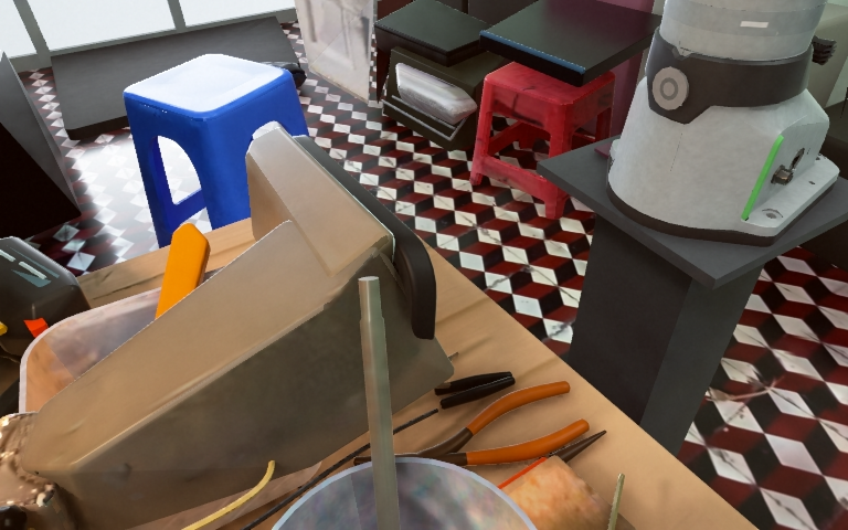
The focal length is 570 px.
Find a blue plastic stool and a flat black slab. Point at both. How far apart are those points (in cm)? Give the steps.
Blue plastic stool: at (231, 93), depth ≈ 117.6 cm
Flat black slab: at (553, 31), depth ≈ 144.4 cm
Difference in the image plane ≈ 76.6 cm
Depth difference = 144.4 − 117.6 = 26.8 cm
Distance = √(difference in the image plane² + depth difference²) = √(76.6² + 26.8²) = 81.2 cm
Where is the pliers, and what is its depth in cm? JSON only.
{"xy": [451, 452], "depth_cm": 34.1}
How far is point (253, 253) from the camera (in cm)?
26.8
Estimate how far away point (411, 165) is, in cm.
179.5
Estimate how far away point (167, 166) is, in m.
1.832
